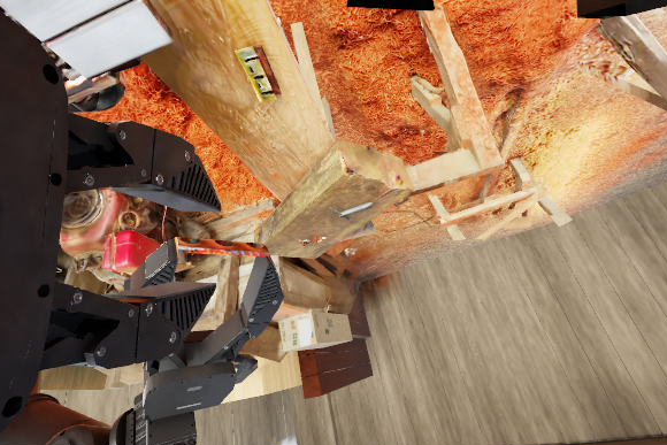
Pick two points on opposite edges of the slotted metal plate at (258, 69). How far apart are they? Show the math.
Actual span ~ 7.9 cm
Edge pixels: (247, 47), (273, 99)
Span in the image = sqrt((273 - 247)**2 + (99 - 47)**2) = 58 px
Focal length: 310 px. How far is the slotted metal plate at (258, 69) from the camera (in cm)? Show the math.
Depth = focal length * actual span / span in the image = 310 * 7.9 / 58 = 42.2 cm
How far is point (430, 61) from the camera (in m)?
1.12
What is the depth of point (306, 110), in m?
0.47
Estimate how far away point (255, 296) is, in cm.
27.6
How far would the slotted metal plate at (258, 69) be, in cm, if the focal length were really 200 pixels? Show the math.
Depth = focal length * actual span / span in the image = 200 * 7.9 / 58 = 27.2 cm
